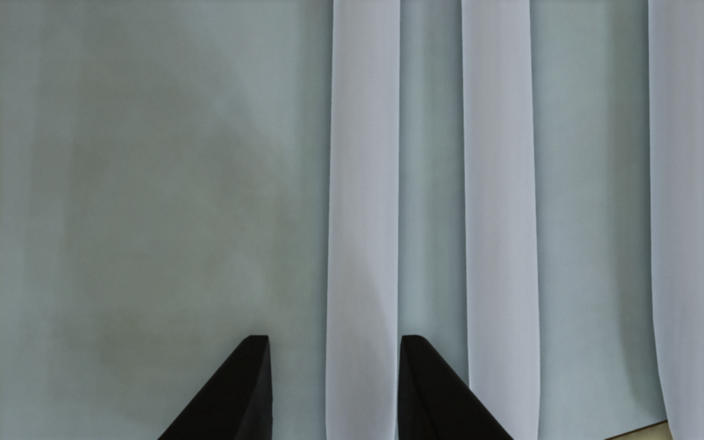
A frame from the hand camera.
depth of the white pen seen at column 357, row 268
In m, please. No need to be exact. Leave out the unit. 0.12
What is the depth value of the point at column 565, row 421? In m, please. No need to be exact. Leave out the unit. 0.13
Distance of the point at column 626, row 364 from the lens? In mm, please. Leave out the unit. 129
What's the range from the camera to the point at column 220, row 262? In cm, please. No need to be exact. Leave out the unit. 13
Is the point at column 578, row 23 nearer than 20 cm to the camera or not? yep
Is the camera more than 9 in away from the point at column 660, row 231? nope
